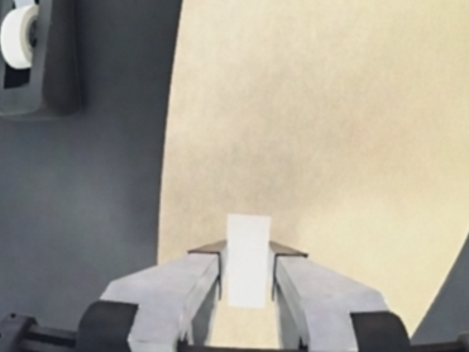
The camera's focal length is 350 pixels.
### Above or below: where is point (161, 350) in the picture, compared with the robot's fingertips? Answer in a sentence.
In the picture, point (161, 350) is below the robot's fingertips.

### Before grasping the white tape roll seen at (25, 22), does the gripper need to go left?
Yes

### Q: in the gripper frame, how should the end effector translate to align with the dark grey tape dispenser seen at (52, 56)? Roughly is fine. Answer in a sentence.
Correction is 15cm left and 10cm up.

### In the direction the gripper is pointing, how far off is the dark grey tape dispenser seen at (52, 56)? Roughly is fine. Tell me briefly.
Approx. 10cm.

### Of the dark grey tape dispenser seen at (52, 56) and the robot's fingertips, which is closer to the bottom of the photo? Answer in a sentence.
The robot's fingertips are nearer the bottom of the photo than the dark grey tape dispenser seen at (52, 56).

